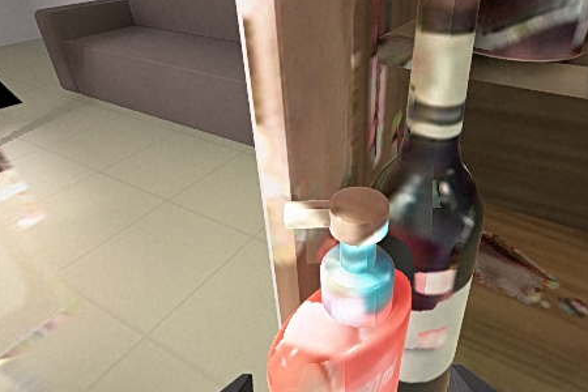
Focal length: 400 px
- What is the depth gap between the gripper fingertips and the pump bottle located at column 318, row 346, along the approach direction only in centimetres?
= 3.6
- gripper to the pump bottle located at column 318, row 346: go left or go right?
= left
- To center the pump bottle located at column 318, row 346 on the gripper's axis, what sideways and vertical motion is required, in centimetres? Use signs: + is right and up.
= [-1.2, -1.3]
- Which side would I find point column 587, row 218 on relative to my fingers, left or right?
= right
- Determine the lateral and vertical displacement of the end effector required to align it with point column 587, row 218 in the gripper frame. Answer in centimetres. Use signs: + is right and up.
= [27.5, -6.9]
